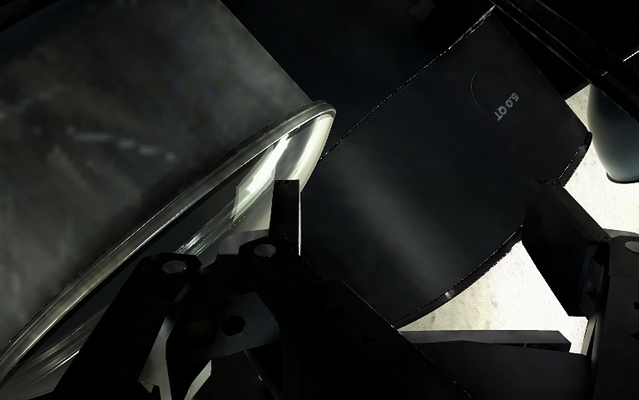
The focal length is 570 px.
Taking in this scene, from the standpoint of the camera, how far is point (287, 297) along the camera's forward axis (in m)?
0.100

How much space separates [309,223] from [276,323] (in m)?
0.314

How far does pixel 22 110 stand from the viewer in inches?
6.83

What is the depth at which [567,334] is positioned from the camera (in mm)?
756

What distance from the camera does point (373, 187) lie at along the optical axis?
39.2cm

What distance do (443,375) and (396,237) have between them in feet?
1.049

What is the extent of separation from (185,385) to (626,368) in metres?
0.081

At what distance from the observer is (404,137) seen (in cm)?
38.5

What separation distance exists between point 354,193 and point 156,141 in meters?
0.231

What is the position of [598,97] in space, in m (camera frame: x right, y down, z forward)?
(0.332, -0.121, 0.677)

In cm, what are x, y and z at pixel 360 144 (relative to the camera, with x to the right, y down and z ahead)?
(2.8, -3.8, 38.6)

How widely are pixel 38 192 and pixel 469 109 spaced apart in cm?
30.8

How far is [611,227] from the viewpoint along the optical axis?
35.10 inches

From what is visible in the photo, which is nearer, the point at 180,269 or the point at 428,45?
the point at 180,269

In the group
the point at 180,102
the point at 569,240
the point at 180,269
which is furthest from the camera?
the point at 180,102

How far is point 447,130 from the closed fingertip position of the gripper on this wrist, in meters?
0.232

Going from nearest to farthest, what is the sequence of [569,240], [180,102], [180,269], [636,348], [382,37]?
[636,348] → [180,269] → [569,240] → [180,102] → [382,37]

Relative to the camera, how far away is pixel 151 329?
0.098 m

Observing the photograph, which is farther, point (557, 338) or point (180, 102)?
point (180, 102)

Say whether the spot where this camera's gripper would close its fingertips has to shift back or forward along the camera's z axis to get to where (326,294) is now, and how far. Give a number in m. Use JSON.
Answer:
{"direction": "back", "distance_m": 0.074}

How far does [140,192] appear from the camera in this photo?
0.175 metres

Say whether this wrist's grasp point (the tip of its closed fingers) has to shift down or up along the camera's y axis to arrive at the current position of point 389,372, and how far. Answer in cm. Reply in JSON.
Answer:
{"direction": "down", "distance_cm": 2.5}

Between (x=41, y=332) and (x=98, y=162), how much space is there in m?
0.053

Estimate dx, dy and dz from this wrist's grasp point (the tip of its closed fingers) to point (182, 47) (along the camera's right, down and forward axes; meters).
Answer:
(-0.075, -0.053, 0.025)

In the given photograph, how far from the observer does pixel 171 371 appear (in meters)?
0.120

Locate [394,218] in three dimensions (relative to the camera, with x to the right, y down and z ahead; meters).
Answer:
(0.052, 0.013, 0.395)

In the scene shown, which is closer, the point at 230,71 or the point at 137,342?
the point at 137,342
